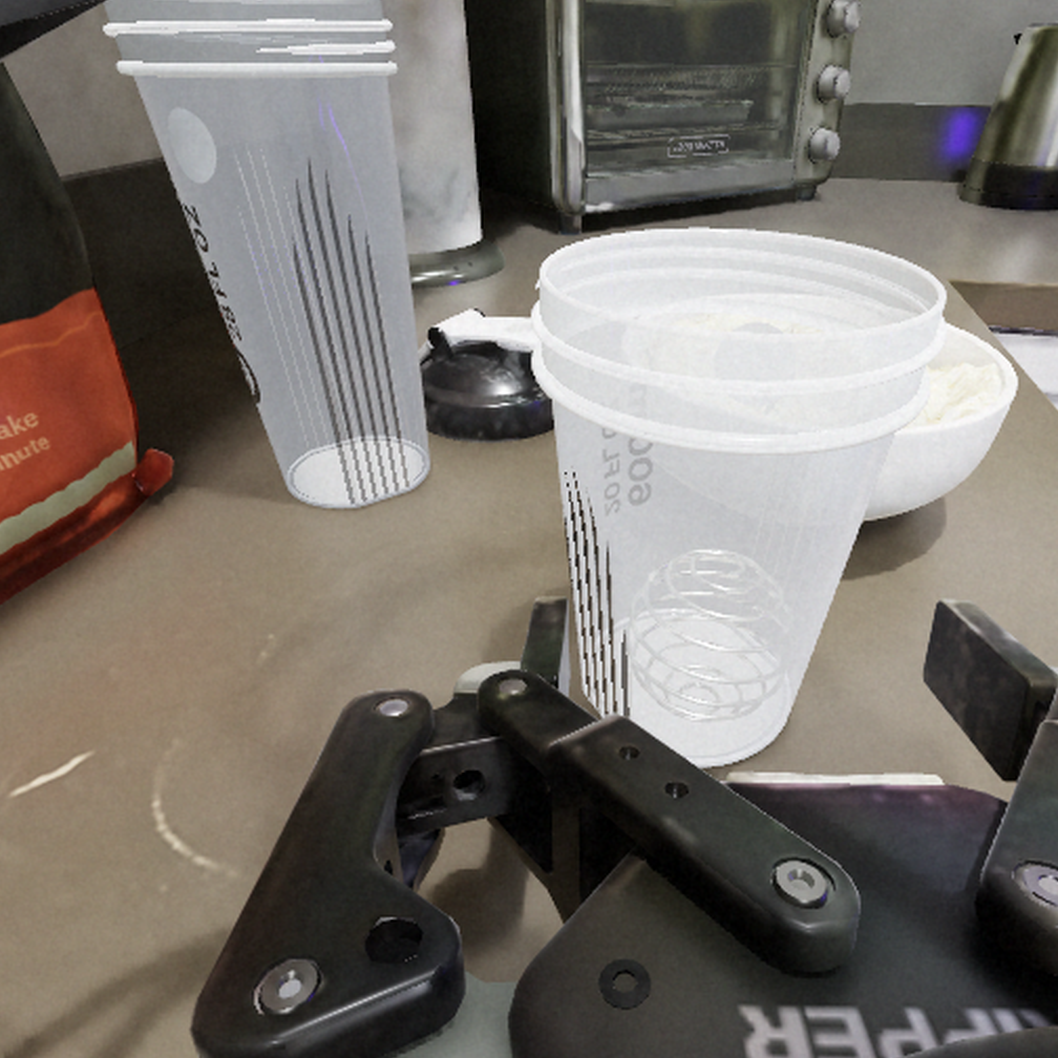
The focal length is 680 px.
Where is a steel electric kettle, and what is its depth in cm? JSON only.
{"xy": [1044, 181], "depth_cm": 89.5}
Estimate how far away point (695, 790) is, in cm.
8.2
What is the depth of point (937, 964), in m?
0.07
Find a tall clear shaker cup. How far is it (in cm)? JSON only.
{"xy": [341, 357], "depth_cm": 27.5}
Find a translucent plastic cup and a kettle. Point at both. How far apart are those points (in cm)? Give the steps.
Translucent plastic cup: pixel (721, 360), depth: about 12.0 cm
Kettle: pixel (1033, 97), depth: about 86.1 cm
Difference across the image: about 77.0 cm
Depth difference = 86.1 - 12.0 = 74.1 cm
Straight-line distance = sqrt(difference across the image^2 + depth difference^2) = sqrt(77.0^2 + 74.1^2) = 106.9 cm
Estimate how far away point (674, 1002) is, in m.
0.07
